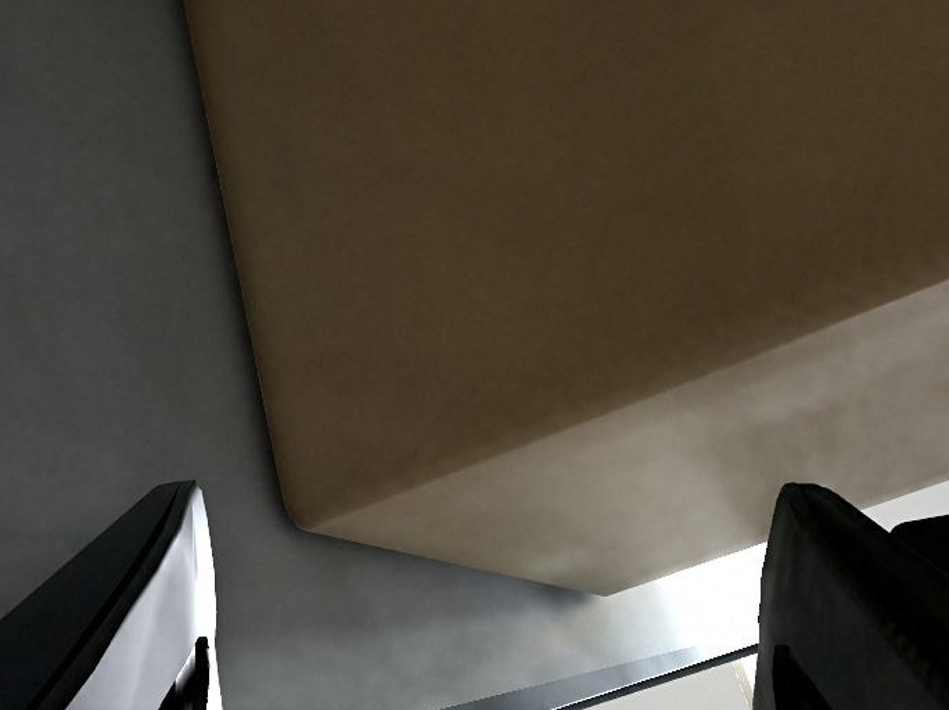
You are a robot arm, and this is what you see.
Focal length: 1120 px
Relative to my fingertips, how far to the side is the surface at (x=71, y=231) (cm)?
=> Something like 4.7 cm to the left.
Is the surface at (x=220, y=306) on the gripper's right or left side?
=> Looks like left.
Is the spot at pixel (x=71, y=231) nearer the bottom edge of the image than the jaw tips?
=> No.
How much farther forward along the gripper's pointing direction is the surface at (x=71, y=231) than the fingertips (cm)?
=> The surface at (x=71, y=231): 4.9 cm.
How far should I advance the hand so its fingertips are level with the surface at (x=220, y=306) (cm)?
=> The surface at (x=220, y=306) is 6.7 cm ahead.
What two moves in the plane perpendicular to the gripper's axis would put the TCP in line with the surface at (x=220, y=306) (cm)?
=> Go 3.4 cm to the left and 1.9 cm down.
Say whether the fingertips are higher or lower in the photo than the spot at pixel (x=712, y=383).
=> In the photo, the fingertips appear lower than the spot at pixel (x=712, y=383).
